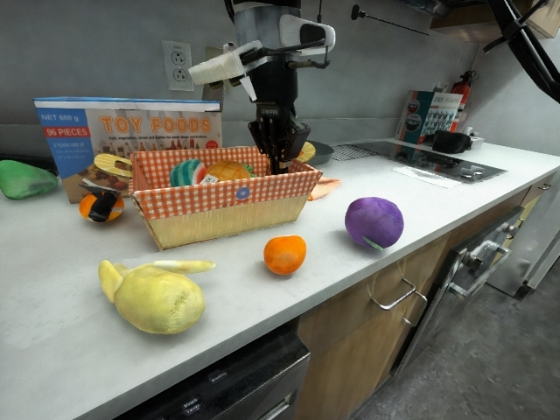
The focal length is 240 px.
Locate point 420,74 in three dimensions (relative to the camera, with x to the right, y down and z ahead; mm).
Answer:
(733, -706, 1254)

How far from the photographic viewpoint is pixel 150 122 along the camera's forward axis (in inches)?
17.08

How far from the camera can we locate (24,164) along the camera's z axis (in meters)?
0.435

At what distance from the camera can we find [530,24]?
0.952m

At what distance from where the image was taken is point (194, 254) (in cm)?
33.7

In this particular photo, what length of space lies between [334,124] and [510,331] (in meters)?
1.473

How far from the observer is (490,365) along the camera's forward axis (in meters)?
1.130

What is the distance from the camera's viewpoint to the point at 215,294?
0.909ft

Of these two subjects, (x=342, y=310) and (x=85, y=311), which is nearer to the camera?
(x=85, y=311)

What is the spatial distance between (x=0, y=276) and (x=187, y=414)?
10.57 inches

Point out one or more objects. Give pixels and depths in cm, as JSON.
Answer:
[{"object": "orange toy", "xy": [113, 205], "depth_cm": 37.2}, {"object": "banana plush toy", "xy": [148, 286], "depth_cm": 21.3}, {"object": "green toy", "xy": [16, 182], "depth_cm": 41.3}, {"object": "freezer door", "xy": [545, 263], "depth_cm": 137.0}, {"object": "oven door", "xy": [448, 300], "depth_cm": 82.5}, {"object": "purple toy", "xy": [378, 219], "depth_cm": 33.4}]

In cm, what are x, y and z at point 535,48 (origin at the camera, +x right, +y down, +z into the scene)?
(12.2, -7.7, 11.4)

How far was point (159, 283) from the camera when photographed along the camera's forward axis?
0.214 metres

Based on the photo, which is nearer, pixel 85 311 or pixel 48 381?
pixel 48 381

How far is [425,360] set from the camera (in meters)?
1.129

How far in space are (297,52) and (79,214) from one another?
43.0cm

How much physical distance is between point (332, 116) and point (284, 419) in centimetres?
101.1

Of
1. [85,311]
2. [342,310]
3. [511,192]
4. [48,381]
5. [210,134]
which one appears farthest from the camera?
[511,192]
